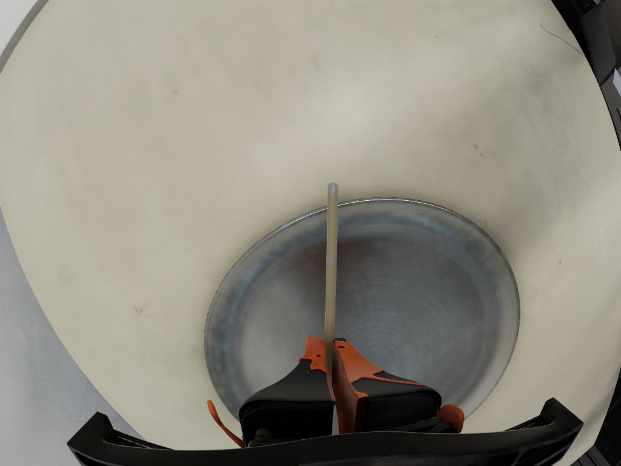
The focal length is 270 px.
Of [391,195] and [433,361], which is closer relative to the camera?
[391,195]

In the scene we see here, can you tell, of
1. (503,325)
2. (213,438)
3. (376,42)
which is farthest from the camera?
(213,438)

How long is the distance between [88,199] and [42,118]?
132 millimetres

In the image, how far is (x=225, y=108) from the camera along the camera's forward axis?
162mm

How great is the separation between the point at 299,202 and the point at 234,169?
49 millimetres

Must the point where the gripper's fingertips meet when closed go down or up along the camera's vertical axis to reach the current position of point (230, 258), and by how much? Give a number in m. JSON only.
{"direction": "up", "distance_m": 0.047}

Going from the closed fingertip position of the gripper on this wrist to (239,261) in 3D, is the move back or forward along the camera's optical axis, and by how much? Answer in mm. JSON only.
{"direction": "forward", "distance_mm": 35}

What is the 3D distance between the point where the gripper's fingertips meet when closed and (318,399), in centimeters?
7.3

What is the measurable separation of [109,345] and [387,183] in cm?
30.1

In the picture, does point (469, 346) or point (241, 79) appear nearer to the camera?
point (241, 79)

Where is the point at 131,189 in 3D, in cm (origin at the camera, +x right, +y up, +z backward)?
(-13.9, 3.4, -17.5)

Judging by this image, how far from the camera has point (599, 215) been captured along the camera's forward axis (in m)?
0.160

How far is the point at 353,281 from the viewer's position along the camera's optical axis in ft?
0.591

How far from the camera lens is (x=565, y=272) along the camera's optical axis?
172 mm

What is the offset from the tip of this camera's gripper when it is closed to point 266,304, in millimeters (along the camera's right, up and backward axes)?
(-41, 14, -57)

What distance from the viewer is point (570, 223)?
0.164m

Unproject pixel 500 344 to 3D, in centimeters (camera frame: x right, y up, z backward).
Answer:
(16.7, -9.8, -18.1)

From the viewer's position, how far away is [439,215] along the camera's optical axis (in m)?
0.158

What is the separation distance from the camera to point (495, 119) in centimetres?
15.4

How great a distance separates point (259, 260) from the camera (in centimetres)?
17.3

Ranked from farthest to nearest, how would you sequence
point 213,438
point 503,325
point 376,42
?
point 213,438 → point 503,325 → point 376,42

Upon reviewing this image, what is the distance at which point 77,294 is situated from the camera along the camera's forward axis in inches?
7.79

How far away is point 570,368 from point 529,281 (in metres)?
0.195

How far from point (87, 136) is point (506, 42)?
36.6 centimetres

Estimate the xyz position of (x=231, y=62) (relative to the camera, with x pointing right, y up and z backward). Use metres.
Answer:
(-0.055, 0.119, -0.155)

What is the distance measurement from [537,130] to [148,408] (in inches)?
18.57
